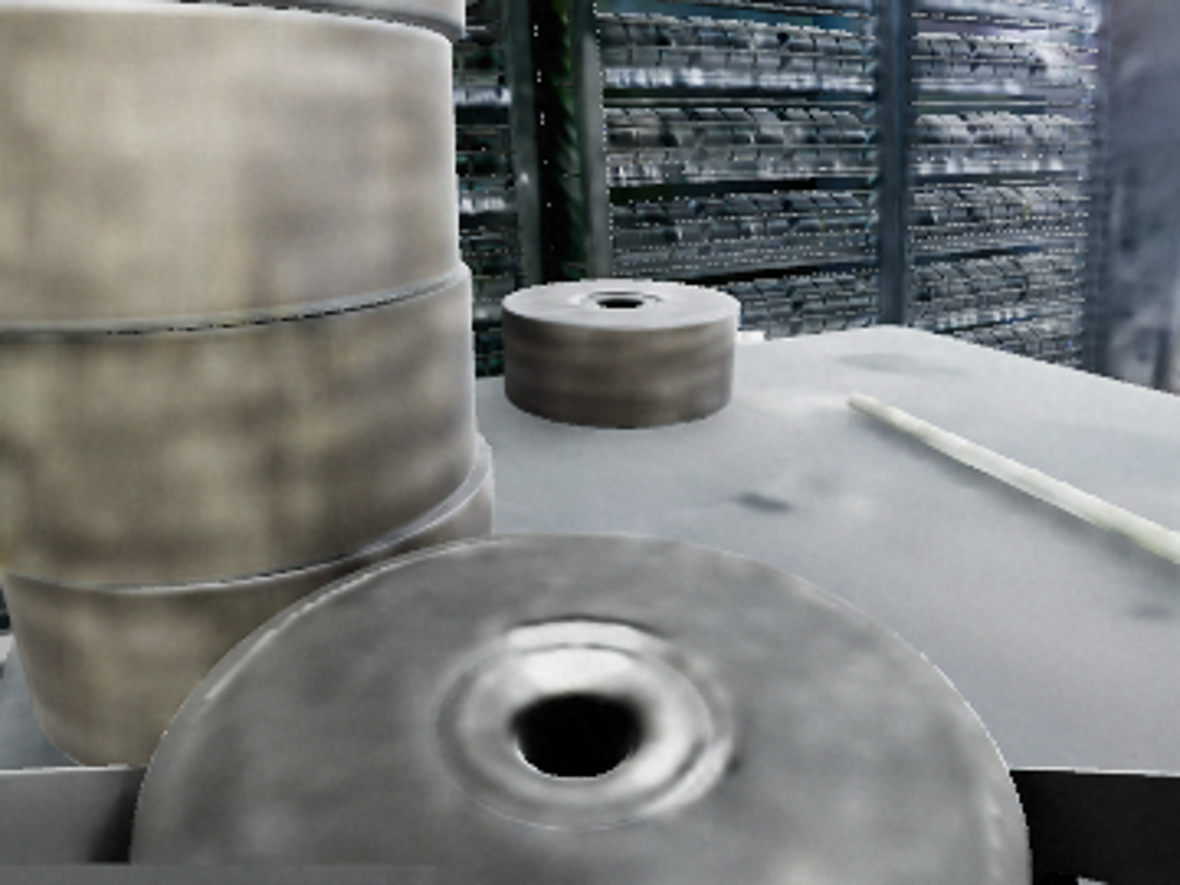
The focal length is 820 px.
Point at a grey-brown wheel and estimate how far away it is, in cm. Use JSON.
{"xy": [93, 467], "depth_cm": 11.8}
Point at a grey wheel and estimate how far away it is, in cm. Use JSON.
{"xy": [555, 352], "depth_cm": 30.8}
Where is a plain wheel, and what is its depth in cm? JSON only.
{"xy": [14, 158], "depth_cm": 10.1}
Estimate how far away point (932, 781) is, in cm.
8.8
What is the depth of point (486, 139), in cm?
116.9
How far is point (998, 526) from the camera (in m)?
0.23
